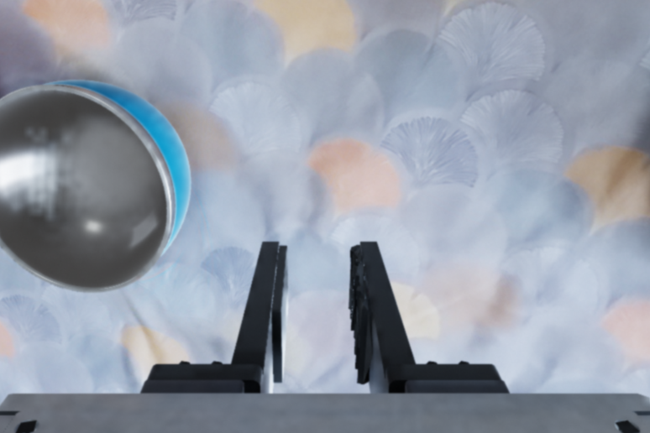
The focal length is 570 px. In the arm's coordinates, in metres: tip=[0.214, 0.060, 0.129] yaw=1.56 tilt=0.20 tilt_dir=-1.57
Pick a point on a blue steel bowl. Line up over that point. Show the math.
Blue steel bowl: at (65, 205)
Going straight down, the gripper lands at: (360, 167)
Offset right in the picture ≈ -0.190 m
Offset up in the picture ≈ -0.032 m
Picture right, in the arm's axes = (cos(yaw), sin(yaw)) = (cos(1.56), sin(1.56)) = (0.011, 1.000)
Picture up, in the arm's axes = (-sin(yaw), cos(yaw)) = (-1.000, 0.011)
Move = offset right × picture right + offset up × picture up = -0.190 × (0.011, 1.000) + (-0.032) × (-1.000, 0.011) = (0.030, -0.190) m
Target = tip + move = (0.214, 0.060) + (0.030, -0.190) = (0.244, -0.130) m
Distance to move = √(0.030² + (-0.190)²) = 0.192 m
Already lined up (within 0.02 m)? 0.192 ≥ 0.02, so no
